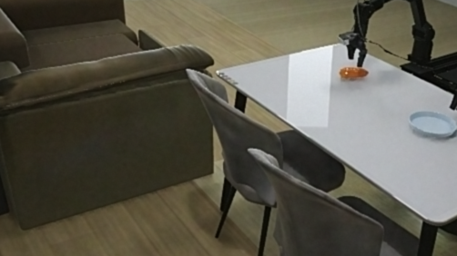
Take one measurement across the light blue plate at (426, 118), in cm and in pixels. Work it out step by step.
True span ~ 17.4 cm
Edge pixels: (409, 121), (456, 127)
Span in the image = sqrt((456 - 409)**2 + (127 - 121)**2) = 47 px
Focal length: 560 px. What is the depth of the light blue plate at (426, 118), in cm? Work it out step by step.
Depth = focal length * true span / span in the image = 560 * 17.4 / 47 = 207.3 cm
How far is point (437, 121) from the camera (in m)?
2.144
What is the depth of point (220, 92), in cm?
221.3
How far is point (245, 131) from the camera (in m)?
1.966
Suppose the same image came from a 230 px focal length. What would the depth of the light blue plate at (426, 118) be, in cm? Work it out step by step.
Depth = focal length * true span / span in the image = 230 * 17.4 / 47 = 85.1 cm
